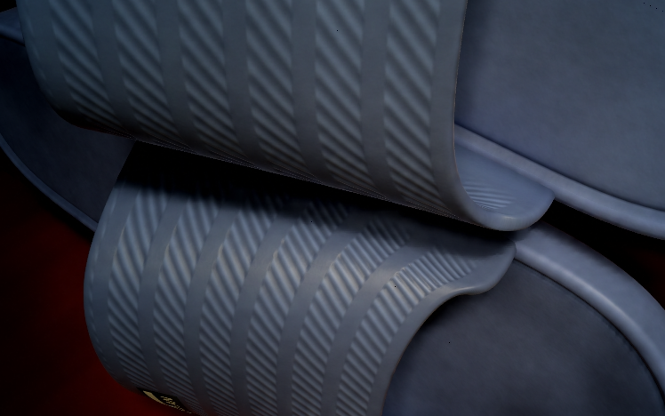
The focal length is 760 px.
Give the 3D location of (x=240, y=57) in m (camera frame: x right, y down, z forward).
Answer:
(-0.014, -0.023, 0.116)

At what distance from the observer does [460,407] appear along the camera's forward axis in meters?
0.205

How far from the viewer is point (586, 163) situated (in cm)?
13.9

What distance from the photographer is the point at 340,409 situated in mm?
175

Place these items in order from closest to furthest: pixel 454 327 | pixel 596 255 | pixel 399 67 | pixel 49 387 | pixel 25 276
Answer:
1. pixel 399 67
2. pixel 596 255
3. pixel 454 327
4. pixel 49 387
5. pixel 25 276

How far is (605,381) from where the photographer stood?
164 millimetres

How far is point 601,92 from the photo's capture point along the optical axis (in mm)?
131

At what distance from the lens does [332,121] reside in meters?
0.120

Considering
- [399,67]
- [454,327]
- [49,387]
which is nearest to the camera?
[399,67]

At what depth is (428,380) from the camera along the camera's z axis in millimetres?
207

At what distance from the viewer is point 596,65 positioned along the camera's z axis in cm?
12.9

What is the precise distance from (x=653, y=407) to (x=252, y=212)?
0.307ft

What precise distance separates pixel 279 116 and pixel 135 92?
2.5 centimetres

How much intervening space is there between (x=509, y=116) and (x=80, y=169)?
0.564 ft

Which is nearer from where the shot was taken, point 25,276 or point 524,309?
point 524,309

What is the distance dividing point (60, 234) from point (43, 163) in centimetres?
5.5

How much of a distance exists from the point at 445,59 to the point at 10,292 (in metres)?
0.247

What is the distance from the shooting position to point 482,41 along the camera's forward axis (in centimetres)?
14.1

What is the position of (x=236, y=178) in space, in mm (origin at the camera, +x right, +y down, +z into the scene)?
(-22, -7, 173)

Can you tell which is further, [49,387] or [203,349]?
[49,387]

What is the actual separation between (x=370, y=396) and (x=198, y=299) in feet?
0.142

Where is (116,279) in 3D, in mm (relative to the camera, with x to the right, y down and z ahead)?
(-47, 16, 166)

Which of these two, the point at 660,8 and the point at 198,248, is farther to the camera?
the point at 198,248
